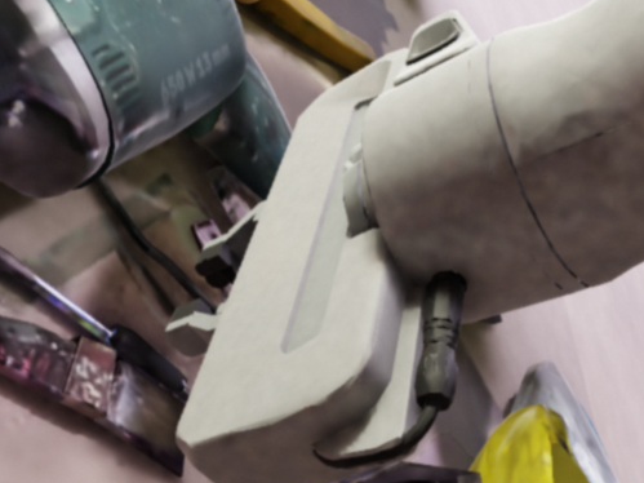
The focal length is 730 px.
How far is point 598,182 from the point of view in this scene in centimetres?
20.1

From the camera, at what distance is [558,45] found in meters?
0.211

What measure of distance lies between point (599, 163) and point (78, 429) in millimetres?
274

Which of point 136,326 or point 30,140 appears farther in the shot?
point 136,326

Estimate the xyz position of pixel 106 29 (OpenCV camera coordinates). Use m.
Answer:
(-0.098, -0.097, 0.334)

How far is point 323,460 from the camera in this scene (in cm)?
20.7

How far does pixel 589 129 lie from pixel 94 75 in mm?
216

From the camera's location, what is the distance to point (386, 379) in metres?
0.208

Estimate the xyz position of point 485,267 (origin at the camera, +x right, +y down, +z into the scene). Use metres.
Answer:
(0.050, 0.008, 0.223)

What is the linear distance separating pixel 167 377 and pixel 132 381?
0.024m

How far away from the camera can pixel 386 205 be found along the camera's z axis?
228 mm

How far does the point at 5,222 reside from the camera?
0.361 m

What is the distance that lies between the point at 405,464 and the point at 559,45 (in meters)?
0.249

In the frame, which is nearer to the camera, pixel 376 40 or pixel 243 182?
pixel 243 182

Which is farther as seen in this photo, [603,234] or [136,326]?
[136,326]

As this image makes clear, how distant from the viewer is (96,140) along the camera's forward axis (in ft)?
1.051

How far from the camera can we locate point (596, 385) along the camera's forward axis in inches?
42.60
